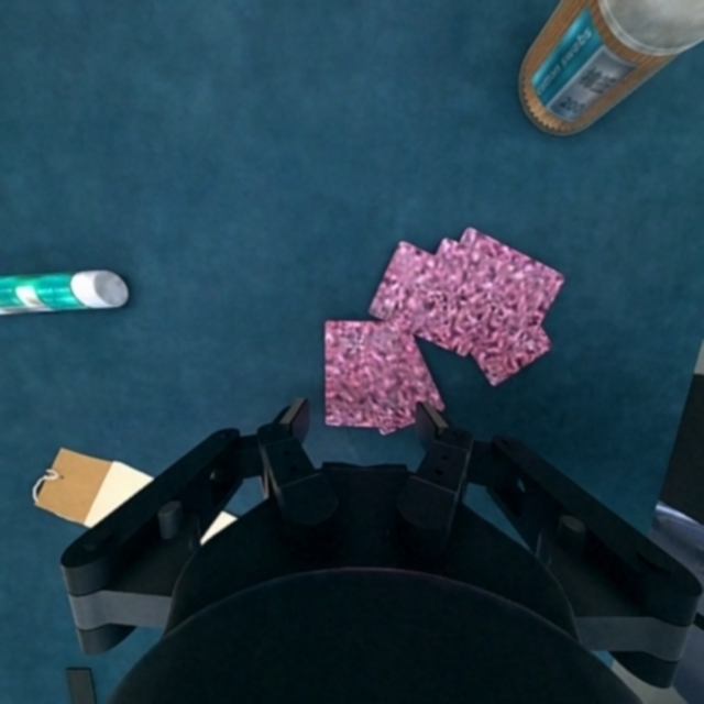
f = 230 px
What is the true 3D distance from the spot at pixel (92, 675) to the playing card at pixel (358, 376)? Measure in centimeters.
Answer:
Roughly 40.2cm
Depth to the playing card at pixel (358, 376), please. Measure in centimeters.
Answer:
Roughly 18.7cm
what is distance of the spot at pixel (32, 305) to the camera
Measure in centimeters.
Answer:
Roughly 15.9cm
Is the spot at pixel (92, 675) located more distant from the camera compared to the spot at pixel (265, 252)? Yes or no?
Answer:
Yes
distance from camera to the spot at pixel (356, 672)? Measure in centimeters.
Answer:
Roughly 1.8cm
